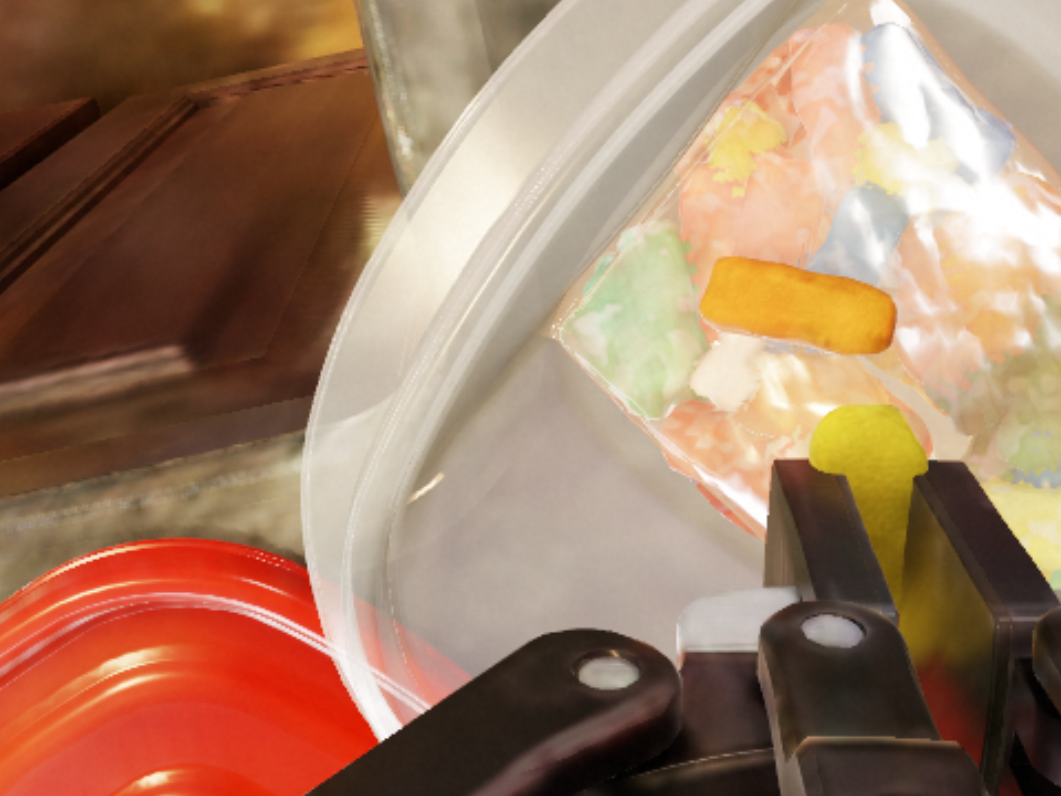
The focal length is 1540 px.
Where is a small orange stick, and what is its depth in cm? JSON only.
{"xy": [757, 310], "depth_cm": 23.3}
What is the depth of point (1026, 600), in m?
0.134
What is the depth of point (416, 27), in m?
0.259
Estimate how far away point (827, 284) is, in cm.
23.1
